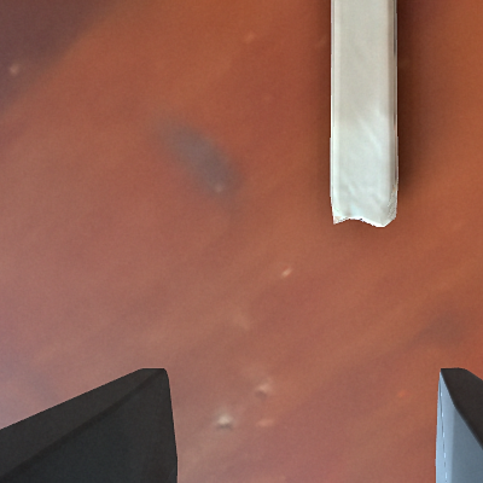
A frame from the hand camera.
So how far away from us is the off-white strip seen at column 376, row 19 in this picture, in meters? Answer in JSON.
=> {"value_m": 0.120}
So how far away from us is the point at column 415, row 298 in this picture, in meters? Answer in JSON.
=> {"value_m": 0.145}
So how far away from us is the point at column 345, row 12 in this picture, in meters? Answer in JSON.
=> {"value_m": 0.120}
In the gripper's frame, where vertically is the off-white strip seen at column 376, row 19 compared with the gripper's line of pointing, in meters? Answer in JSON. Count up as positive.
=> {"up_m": 0.036}
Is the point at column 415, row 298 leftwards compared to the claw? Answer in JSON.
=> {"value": false}
